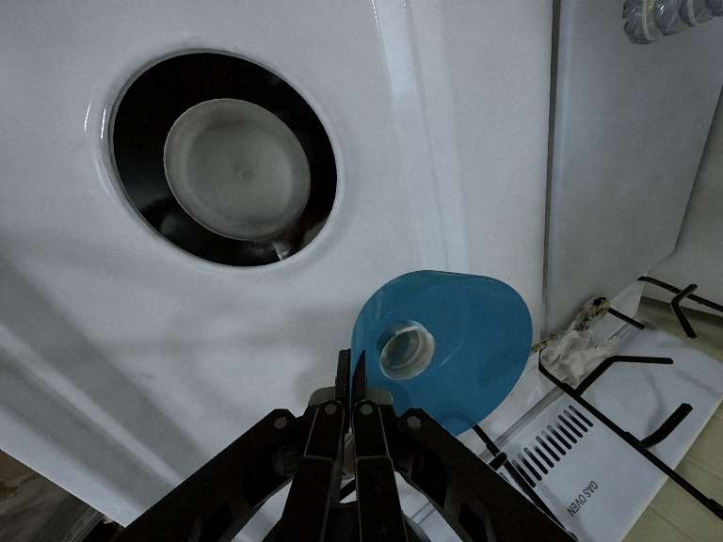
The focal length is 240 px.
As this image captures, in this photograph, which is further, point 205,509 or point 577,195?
point 577,195

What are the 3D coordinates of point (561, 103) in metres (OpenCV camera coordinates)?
(0.141, -0.119, 0.168)

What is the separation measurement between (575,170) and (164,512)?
0.302m

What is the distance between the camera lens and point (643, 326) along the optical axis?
0.277 m

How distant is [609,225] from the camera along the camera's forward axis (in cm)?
24.3

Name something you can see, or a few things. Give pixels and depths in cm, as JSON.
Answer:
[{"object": "metal spoon", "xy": [587, 313], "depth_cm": 27.6}, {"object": "black metal rack", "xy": [679, 414], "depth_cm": 22.1}]

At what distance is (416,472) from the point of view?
95 millimetres

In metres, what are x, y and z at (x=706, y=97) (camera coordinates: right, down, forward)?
(0.370, -0.186, 0.255)

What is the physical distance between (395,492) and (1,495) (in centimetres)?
37.1

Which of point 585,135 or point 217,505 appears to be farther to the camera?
point 585,135

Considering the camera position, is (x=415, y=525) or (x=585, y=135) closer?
(x=415, y=525)

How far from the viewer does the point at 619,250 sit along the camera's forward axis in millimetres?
270

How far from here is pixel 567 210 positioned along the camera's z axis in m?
0.203

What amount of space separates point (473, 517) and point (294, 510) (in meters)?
0.062

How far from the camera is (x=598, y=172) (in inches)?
8.16

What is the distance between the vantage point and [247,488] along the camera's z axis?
0.092 m

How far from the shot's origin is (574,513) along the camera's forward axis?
0.788 feet

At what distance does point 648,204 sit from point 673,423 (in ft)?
0.735
